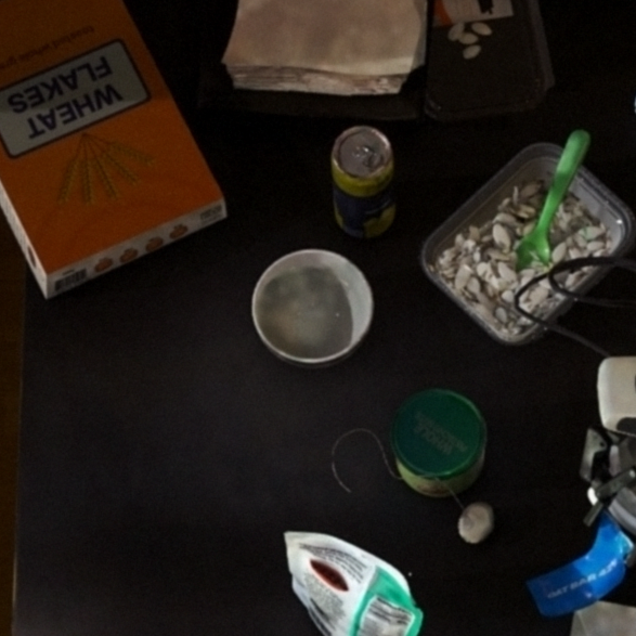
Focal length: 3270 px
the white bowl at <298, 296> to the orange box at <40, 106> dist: 0.31 m.
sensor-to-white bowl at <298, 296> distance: 3.12 m.
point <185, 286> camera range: 3.15 m.
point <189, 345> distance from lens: 3.13 m.
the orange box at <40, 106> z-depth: 3.16 m.
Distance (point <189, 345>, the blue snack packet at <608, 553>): 0.48 m.
